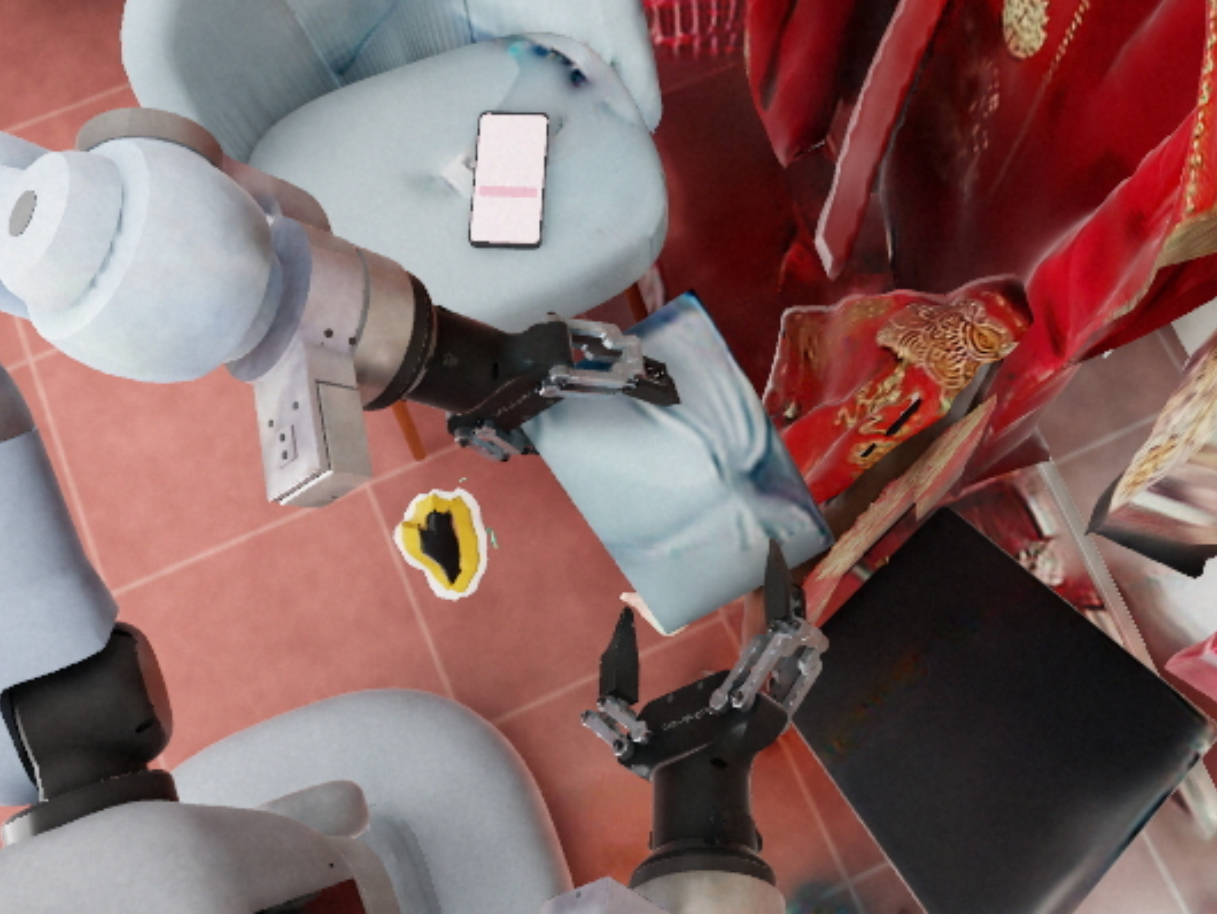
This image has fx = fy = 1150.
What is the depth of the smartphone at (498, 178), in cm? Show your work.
Physical size ~ 8.7 cm
Endpoints: (473, 177), (546, 182)
Apparent size = sqrt((546 - 473)**2 + (182 - 177)**2) = 73 px
Depth = focal length * physical size / apparent size = 1150 * 8.7 / 73 = 137.1 cm
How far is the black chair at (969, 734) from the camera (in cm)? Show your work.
Physical size ~ 39.6 cm
Endpoints: (827, 618), (1120, 857)
Apparent size = sqrt((1120 - 827)**2 + (857 - 618)**2) = 378 px
Depth = focal length * physical size / apparent size = 1150 * 39.6 / 378 = 120.5 cm
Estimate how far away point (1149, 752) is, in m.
1.248
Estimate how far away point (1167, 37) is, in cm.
75.0
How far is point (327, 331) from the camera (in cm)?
49.0
